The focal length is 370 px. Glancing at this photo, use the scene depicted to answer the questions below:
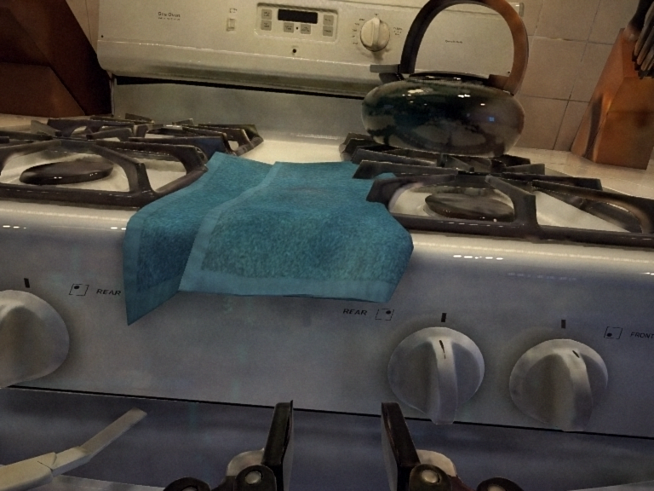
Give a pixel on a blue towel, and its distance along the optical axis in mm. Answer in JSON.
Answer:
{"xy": [191, 247], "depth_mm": 209}

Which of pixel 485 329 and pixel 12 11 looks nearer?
pixel 485 329

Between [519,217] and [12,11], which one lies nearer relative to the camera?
[519,217]

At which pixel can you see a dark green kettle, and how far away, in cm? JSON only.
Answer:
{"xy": [489, 111], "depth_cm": 43.2}

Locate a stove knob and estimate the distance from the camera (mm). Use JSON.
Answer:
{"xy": [443, 362], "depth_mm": 204}

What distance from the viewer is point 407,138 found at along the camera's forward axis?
0.464 meters

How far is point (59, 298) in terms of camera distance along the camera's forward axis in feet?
0.755

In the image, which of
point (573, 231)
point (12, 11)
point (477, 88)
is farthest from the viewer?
point (12, 11)

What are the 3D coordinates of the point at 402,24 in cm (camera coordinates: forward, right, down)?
(64.9, 13.3, -38.9)

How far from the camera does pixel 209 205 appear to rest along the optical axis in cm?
25.9

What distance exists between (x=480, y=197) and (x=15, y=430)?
0.452 m

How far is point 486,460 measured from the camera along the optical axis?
265 millimetres

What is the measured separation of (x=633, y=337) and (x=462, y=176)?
276 mm

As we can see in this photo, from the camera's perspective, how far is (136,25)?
2.107 feet

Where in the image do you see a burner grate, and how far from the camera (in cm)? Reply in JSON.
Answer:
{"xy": [40, 142], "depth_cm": 31.9}

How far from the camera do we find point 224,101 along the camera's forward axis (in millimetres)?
720

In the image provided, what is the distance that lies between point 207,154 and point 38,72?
0.384 m

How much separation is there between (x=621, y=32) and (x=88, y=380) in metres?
0.832

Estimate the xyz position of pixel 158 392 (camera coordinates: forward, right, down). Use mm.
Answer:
(237, -108, 94)

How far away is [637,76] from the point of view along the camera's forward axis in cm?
54.6

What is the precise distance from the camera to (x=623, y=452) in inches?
10.20
